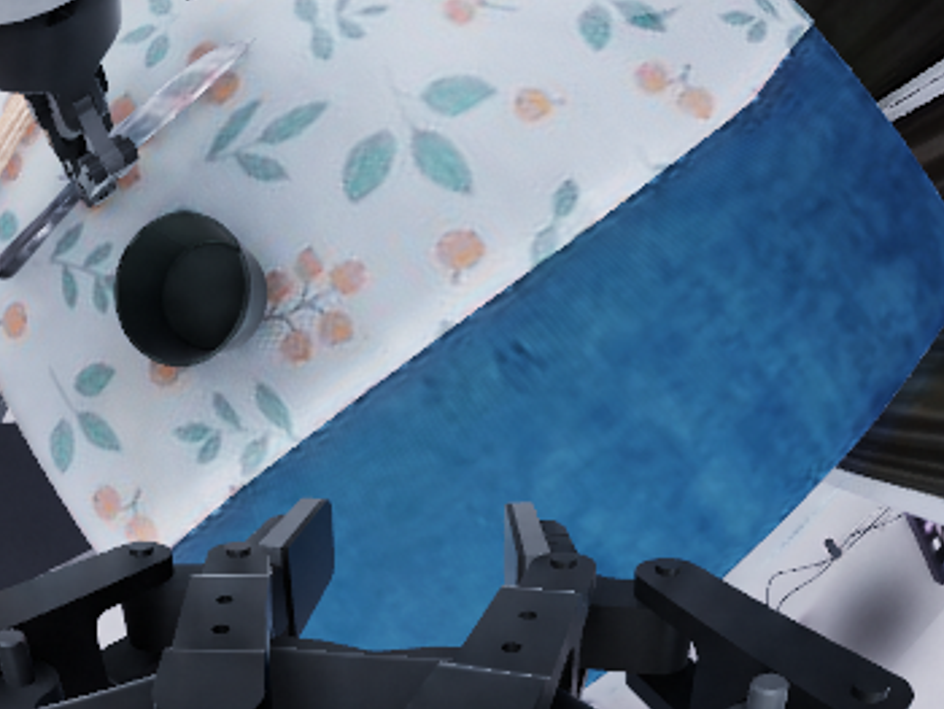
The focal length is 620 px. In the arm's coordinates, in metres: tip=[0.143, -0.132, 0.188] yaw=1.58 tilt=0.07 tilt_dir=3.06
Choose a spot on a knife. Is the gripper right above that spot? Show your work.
Knife: at (200, 76)
Where the gripper would land: (444, 437)
Gap right in the image ≈ -0.142 m
Gap up in the image ≈ 0.199 m
Image right, in the arm's axes = (cos(yaw), sin(yaw)) = (cos(1.58), sin(1.58)) = (-0.009, 1.000)
Image up, in the arm's axes = (-sin(yaw), cos(yaw)) = (-1.000, -0.009)
Move = gap right · image right + gap up · image up = -0.142 · (-0.009, 1.000) + 0.199 · (-1.000, -0.009) = (-0.198, -0.144) m
New position = tip + move = (0.143, -0.132) + (-0.198, -0.144) = (-0.055, -0.276) m
Length of the move = √((-0.198)² + (-0.144)²) = 0.245 m
Lined up (within 0.02 m)? 0.245 ≥ 0.02, so no
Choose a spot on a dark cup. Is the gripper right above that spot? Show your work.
Dark cup: at (203, 276)
Where the gripper would land: (444, 437)
Gap right in the image ≈ -0.135 m
Gap up in the image ≈ 0.085 m
Image right, in the arm's axes = (cos(yaw), sin(yaw)) = (cos(1.58), sin(1.58)) = (-0.009, 1.000)
Image up, in the arm's axes = (-sin(yaw), cos(yaw)) = (-1.000, -0.009)
Move = gap right · image right + gap up · image up = -0.135 · (-0.009, 1.000) + 0.085 · (-1.000, -0.009) = (-0.084, -0.136) m
New position = tip + move = (0.143, -0.132) + (-0.084, -0.136) = (0.059, -0.268) m
Length of the move = √((-0.084)² + (-0.136)²) = 0.160 m
Lined up (within 0.02 m)? 0.160 ≥ 0.02, so no
